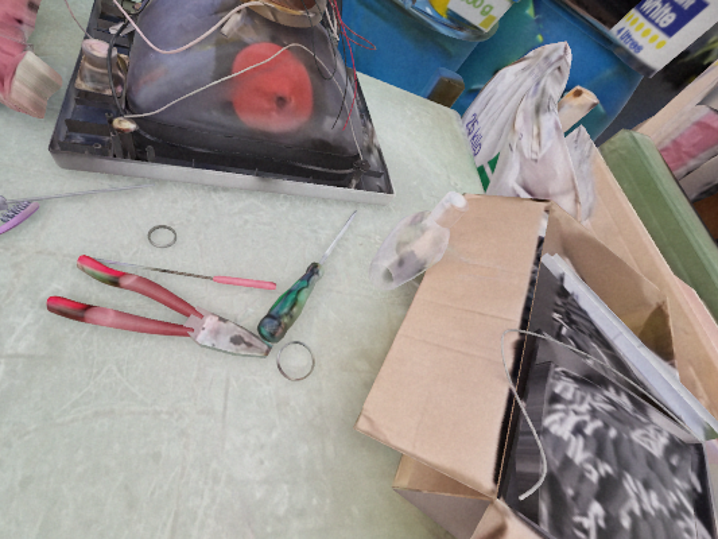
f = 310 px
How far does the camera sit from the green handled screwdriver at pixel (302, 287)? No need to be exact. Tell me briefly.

Maybe 14 inches.

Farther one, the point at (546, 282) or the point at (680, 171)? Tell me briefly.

The farther one is the point at (680, 171).

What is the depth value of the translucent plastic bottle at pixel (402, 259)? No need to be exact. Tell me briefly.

I'd estimate 15 inches.

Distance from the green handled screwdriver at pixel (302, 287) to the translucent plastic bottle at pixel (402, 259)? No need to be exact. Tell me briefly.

Roughly 5 inches.

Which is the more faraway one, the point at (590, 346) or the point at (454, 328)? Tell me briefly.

It's the point at (590, 346).

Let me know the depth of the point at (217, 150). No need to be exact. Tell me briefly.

The camera is 15 inches from the point at (217, 150).

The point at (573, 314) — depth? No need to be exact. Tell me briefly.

It's 17 inches away.

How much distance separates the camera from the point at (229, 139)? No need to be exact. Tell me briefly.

It's about 14 inches away.

